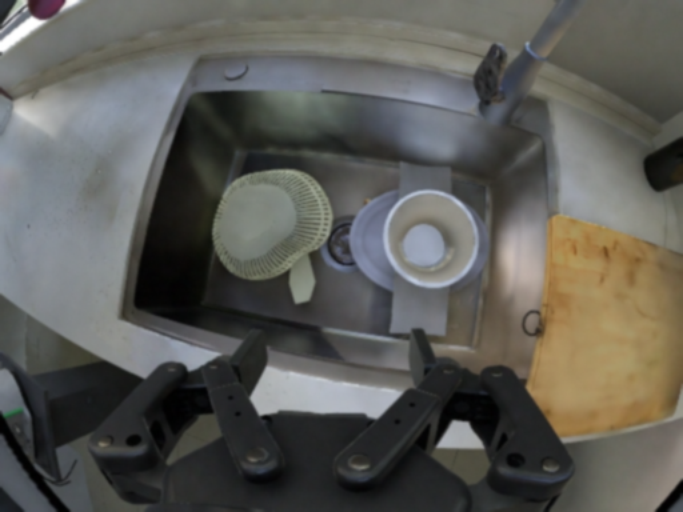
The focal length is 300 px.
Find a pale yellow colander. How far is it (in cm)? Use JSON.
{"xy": [262, 218], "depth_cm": 46.1}
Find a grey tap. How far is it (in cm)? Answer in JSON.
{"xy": [512, 88], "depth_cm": 29.3}
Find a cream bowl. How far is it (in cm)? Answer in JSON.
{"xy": [440, 230], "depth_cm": 51.5}
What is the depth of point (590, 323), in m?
0.299
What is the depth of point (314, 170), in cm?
59.6
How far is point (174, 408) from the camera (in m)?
0.104
